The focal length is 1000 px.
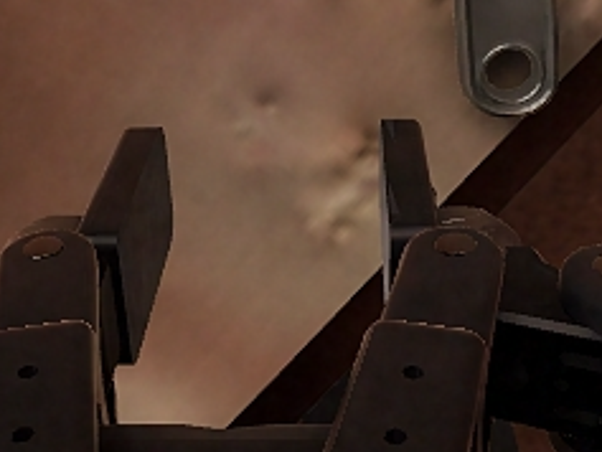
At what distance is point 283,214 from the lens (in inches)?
10.10

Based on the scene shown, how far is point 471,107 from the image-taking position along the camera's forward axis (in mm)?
242

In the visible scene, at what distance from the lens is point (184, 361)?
27.9 centimetres

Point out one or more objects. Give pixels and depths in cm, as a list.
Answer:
- grey adjustable wrench (488, 11): 22.2 cm

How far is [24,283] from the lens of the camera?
12.0 cm

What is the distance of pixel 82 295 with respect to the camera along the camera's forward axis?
0.12 m
